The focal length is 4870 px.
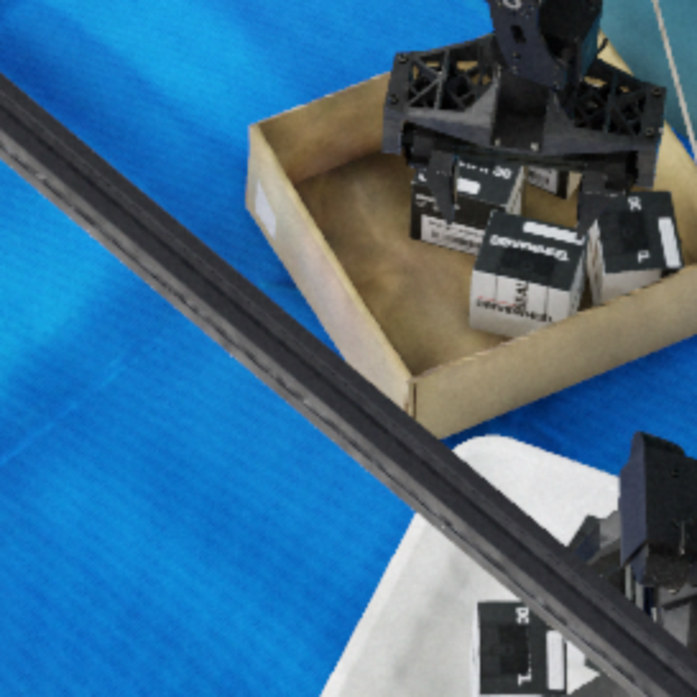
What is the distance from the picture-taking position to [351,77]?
9.699 ft

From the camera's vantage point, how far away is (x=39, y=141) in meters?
1.887

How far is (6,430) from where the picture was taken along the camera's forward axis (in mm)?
2797

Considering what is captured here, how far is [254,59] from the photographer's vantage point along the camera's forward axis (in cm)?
296.3

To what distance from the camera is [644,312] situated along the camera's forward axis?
2795mm

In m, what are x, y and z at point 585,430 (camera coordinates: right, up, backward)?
(0.137, -0.047, -2.804)

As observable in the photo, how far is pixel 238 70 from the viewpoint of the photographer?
2958 mm

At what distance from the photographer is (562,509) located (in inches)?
108.18

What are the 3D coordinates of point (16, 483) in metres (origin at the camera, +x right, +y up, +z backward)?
(-0.189, -0.077, -2.774)

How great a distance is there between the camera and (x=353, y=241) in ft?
9.442

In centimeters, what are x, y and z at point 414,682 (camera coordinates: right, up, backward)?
(3.7, -18.5, -269.5)

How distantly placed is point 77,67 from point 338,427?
1.167 m

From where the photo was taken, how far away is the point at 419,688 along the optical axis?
106.04 inches
